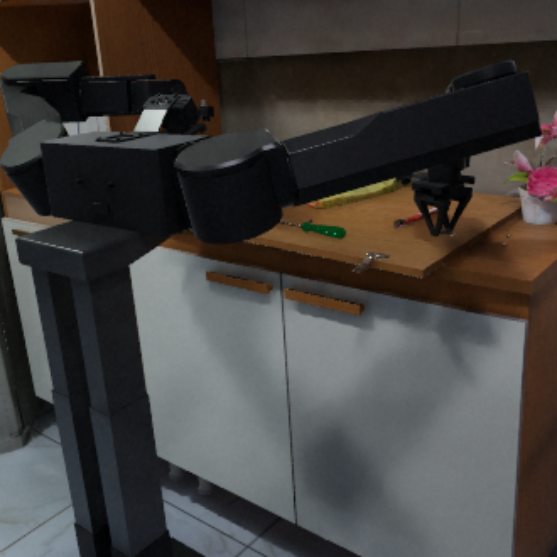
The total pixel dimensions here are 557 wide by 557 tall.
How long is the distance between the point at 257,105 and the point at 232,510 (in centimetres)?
118.8

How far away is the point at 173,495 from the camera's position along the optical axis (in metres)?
2.12

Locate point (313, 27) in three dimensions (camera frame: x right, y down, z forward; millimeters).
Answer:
(85, -639, 1750)

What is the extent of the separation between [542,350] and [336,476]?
0.55 m

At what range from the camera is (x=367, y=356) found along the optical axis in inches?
55.51

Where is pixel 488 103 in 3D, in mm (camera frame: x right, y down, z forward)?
(261, -219, 879)

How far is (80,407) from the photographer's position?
3.369 feet

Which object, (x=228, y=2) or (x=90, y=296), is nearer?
(x=90, y=296)

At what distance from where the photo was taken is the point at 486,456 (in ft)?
4.30

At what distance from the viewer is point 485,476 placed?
132.7 cm

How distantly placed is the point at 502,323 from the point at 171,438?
41.91 inches

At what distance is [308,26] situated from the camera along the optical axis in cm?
175.7

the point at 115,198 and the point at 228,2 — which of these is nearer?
the point at 115,198

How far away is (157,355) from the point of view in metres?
1.85

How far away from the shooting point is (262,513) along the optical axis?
2029 millimetres

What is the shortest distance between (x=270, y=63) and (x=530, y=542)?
131.4 centimetres
